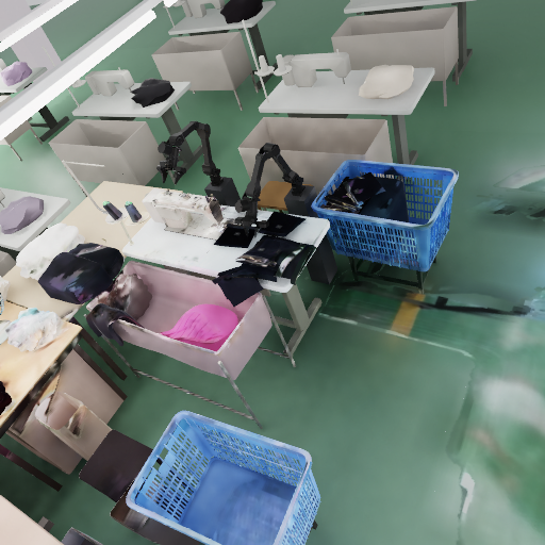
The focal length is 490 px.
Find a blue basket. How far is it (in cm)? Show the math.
Location: (418, 248)
Opposite edges: (316, 199), (449, 222)
Size in the image = √((449 − 316)² + (222 − 199)²) = 135 px
Real size ≈ 77.7 cm
Distance from the camera = focal length × real size ÷ size in the image = 490 × 77.7 ÷ 135 = 282.0 cm
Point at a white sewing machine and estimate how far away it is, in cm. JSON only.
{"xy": [171, 215], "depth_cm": 289.2}
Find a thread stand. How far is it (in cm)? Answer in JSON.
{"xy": [145, 216], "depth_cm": 276.9}
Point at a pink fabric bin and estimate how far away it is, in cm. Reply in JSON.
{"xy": [237, 351], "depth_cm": 247.6}
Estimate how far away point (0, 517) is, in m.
2.042
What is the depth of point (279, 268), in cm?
243.7
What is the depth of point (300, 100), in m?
3.679
